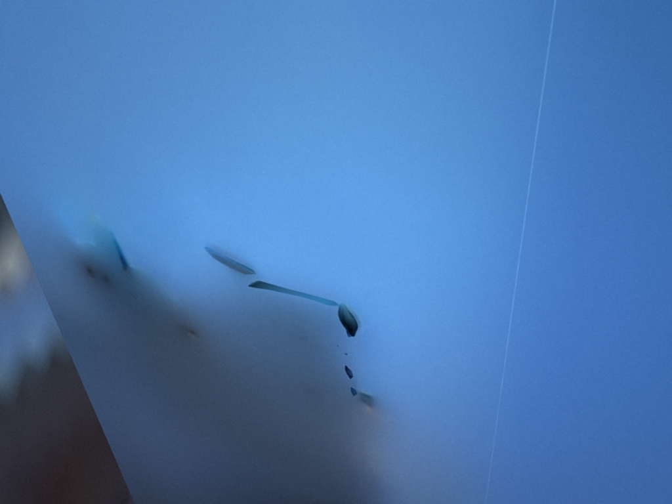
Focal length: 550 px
The surface at 243,268 is less than 0.44 m from camera, true? (Y/N)

N.

Camera distance of the surface at 216,257? Report lengths in metres. No need to be exact.

0.70

What distance separates the surface at 210,252 from the camera? Report lengths in metres. No need to be exact.

0.70

So is the surface at 313,295 further from the camera than 1.5 m, would you say? (Y/N)

N.

Report the point-to-point distance between the surface at 284,292 and the surface at 221,254. Report lengths in metres. No need to be exact.

0.09

What distance is the surface at 307,297 from the camera at? Report lengths in metres. No need to be exact.

0.67

